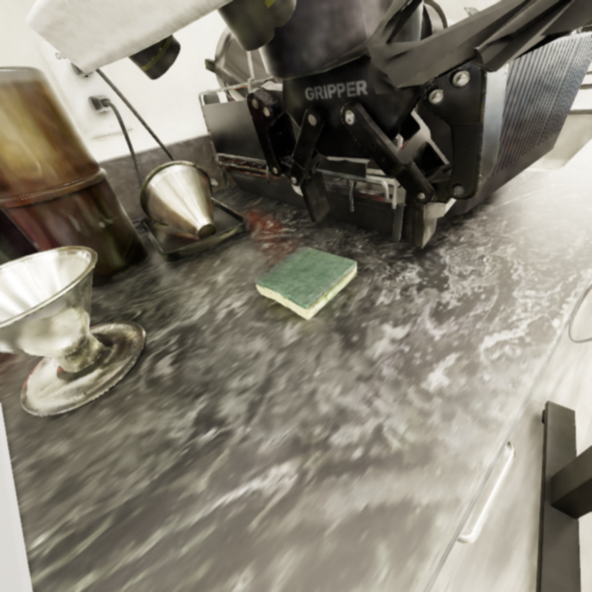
(1) Are the camera and the brown canister @ column 101, row 206 separated by more than 10 cm?
Solution: yes
(2) Are the camera and the spot at column 543, row 482 separated by more than 30 cm?
Solution: yes
(3) Are the camera and the spot at column 164, row 143 separated by more than 100 cm?
Solution: no
